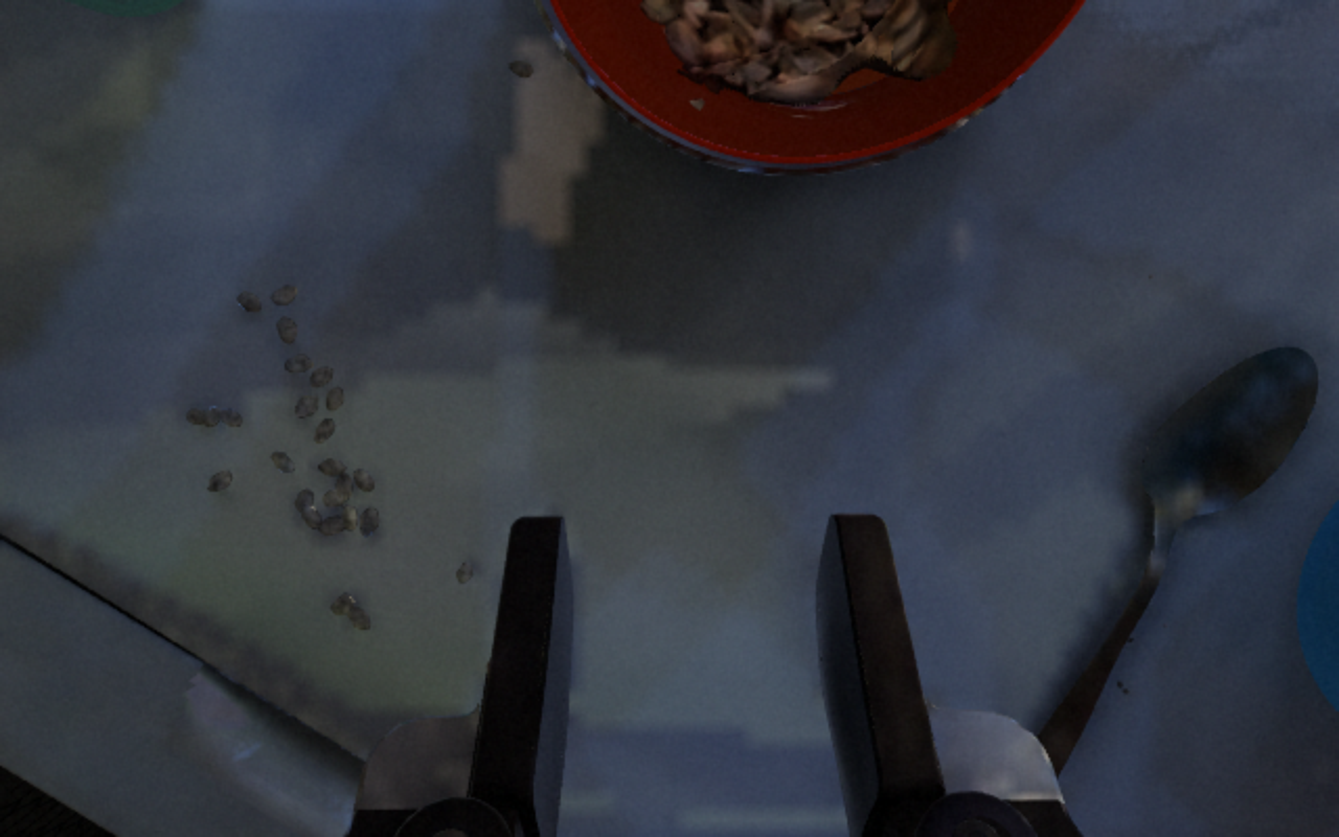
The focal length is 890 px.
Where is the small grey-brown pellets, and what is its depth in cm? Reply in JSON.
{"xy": [310, 515], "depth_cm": 27.7}
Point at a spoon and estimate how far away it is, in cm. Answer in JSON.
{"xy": [1191, 457], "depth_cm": 24.8}
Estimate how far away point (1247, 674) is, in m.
0.260
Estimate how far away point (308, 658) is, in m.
0.290
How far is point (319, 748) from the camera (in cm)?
31.1
